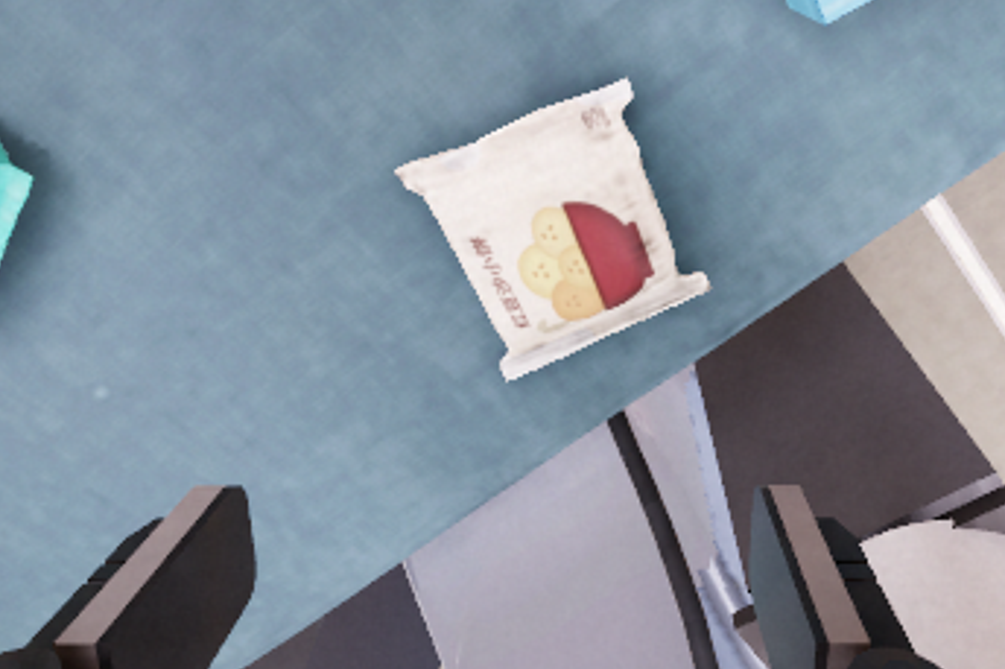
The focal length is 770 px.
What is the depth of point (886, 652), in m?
0.090
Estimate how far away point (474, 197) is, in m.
0.294
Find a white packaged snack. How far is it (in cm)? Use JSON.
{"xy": [518, 205], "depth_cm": 29.2}
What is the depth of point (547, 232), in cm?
29.6
